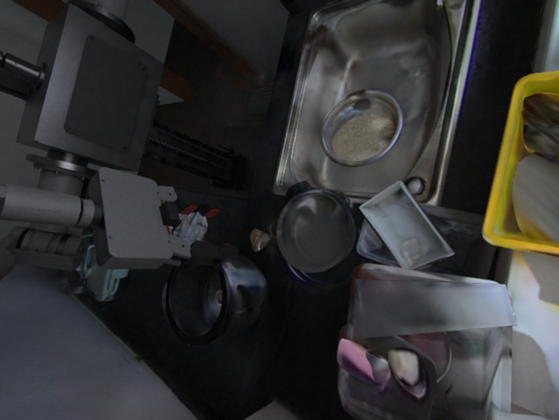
In this image, is the flat grey panel narrower than 1.4 inches? (Y/N)
N.

The silver metal bowl — depth?
33.6 inches.

Give me the range from the camera to the white plastic container at (385, 219).
22.7 inches.

Camera distance of the pot at (328, 224)?
27.3 inches.

